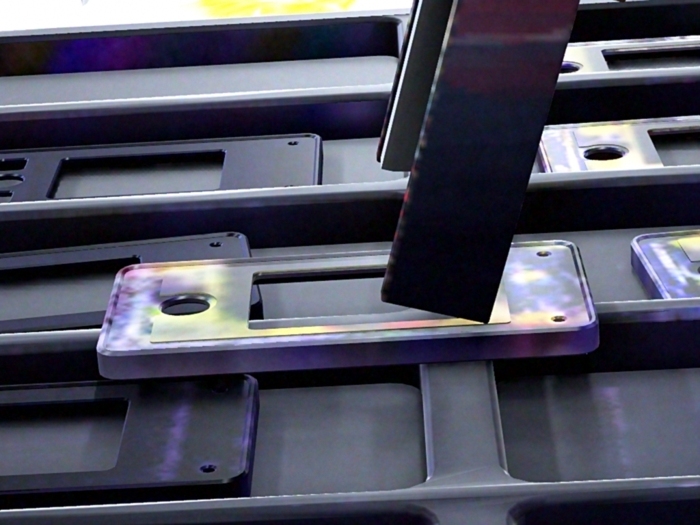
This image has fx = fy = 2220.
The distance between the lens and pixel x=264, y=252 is 56.0 cm.
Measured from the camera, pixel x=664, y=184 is 55.6 cm away.
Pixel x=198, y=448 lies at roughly 44.2 cm from the camera.
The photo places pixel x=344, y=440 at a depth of 45.5 cm.
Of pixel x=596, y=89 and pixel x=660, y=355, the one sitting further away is pixel x=596, y=89.
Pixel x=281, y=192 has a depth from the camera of 56.3 cm.
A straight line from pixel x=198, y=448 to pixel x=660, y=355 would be 10.4 cm long.
